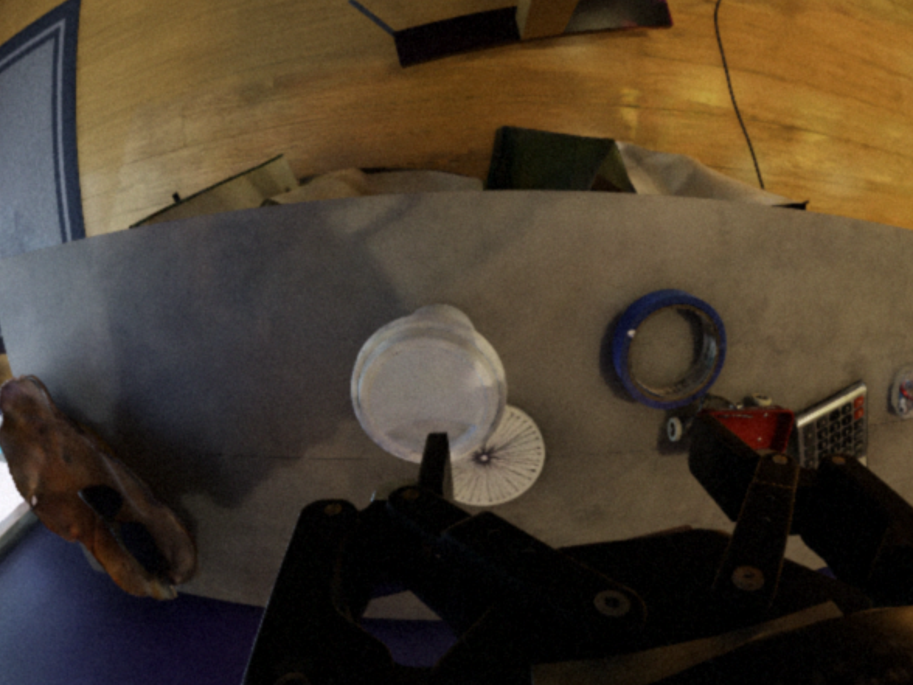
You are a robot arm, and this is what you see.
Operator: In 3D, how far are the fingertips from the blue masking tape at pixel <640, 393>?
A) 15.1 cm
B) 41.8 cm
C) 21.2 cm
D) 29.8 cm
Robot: C
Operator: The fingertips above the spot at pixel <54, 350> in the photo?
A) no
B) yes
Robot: A
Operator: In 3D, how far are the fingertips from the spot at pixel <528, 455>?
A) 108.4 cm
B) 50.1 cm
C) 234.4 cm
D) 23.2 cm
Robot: D
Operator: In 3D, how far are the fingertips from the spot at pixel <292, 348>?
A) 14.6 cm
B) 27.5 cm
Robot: B
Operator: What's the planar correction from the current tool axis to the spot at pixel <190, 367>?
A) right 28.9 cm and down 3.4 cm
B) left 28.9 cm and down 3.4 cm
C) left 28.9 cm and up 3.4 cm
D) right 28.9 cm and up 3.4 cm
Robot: B
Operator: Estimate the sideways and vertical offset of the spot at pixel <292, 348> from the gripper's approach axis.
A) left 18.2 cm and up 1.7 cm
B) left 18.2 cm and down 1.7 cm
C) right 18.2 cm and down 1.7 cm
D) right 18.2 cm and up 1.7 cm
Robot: B
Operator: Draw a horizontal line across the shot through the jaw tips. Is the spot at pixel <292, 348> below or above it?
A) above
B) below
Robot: A
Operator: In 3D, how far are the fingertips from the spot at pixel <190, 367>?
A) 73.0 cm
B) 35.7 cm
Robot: B
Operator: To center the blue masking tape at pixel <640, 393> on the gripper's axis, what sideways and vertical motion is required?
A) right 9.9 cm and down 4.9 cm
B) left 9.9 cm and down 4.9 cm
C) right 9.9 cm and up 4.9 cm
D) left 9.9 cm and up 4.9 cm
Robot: A
